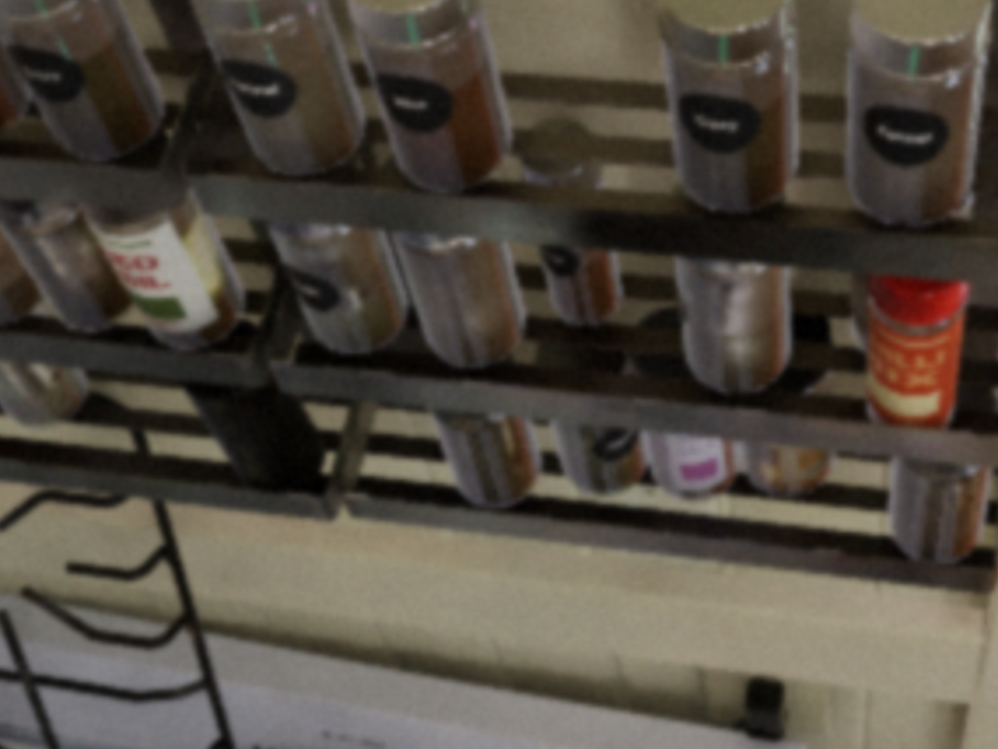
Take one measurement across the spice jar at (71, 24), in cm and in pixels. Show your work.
True span ≈ 4.2 cm
Edge pixels: (10, 55), (118, 1)
Span in pixels = √((118 - 10)² + (55 - 1)²) = 121 px
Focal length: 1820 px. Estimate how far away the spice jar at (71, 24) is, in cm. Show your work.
Depth = focal length · true span / span in pixels = 1820 · 4.2 / 121 = 63.2 cm
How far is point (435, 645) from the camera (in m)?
1.244
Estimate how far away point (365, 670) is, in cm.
123.6
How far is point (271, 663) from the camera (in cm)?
124.7
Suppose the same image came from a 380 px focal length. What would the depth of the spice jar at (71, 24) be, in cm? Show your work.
Depth = focal length · true span / span in pixels = 380 · 4.2 / 121 = 13.2 cm
